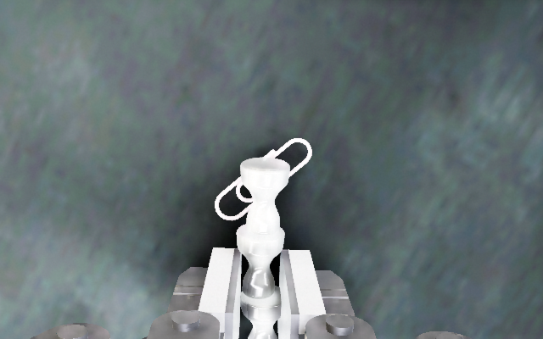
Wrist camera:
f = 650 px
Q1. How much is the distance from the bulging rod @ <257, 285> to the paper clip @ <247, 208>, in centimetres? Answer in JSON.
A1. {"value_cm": 1.8}

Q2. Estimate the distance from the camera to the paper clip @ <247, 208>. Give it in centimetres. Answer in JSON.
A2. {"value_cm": 15.5}

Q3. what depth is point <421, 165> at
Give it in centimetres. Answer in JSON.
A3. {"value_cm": 15.6}

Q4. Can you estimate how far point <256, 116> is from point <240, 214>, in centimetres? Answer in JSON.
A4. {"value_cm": 2.4}

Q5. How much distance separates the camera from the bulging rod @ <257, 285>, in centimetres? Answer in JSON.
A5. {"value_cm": 14.9}

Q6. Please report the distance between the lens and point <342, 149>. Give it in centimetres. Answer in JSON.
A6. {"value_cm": 15.4}

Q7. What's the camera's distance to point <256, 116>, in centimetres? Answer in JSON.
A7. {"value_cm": 15.2}

